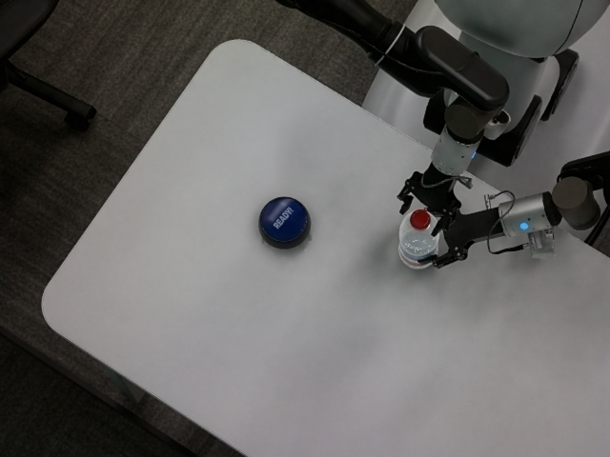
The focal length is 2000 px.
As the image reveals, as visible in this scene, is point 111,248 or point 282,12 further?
point 282,12

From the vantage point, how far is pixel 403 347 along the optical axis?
3.27m

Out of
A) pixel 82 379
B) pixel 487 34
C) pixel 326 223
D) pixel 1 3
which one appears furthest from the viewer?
pixel 82 379

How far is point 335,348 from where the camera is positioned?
128.74 inches

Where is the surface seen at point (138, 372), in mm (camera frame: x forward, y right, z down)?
(3273, -273, 237)

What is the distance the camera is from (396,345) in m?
3.27

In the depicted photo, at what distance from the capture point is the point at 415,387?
10.655 feet

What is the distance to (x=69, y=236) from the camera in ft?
13.52

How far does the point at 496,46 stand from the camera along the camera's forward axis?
310.6 centimetres

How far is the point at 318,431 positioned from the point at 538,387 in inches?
14.30

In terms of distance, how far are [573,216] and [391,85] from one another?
84.1 centimetres

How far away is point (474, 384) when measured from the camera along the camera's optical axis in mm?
3245

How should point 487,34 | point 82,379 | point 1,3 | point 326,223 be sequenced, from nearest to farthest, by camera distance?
point 487,34 → point 326,223 → point 1,3 → point 82,379

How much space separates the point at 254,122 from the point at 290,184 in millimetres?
125

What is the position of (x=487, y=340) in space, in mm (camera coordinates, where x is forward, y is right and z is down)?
(3264, 299, 183)

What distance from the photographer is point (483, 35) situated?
121.62 inches

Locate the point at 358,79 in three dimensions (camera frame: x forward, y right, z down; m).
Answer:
(4.186, 0.113, -0.313)

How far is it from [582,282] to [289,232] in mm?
490

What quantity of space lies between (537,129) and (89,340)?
1045 millimetres

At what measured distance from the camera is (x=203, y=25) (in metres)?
4.23

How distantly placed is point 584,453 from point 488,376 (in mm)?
198

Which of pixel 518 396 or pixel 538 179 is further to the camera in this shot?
pixel 538 179

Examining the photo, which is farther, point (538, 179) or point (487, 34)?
point (538, 179)
